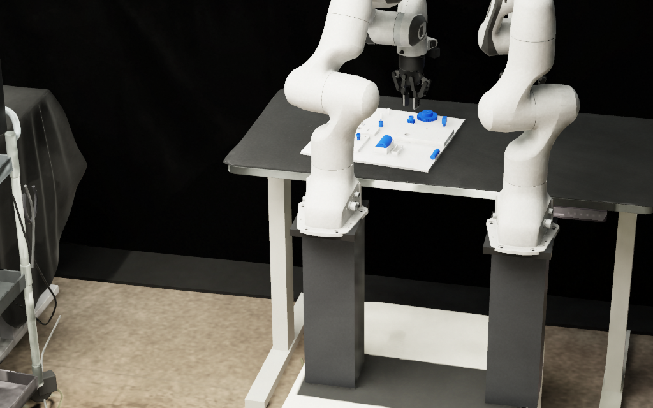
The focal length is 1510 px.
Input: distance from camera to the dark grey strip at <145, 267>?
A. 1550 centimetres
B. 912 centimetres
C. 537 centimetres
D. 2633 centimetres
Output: C
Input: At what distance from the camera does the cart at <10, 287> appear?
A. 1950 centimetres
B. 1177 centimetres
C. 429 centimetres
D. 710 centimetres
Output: C
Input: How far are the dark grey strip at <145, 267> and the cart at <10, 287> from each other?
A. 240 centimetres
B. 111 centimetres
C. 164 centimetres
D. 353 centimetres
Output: B
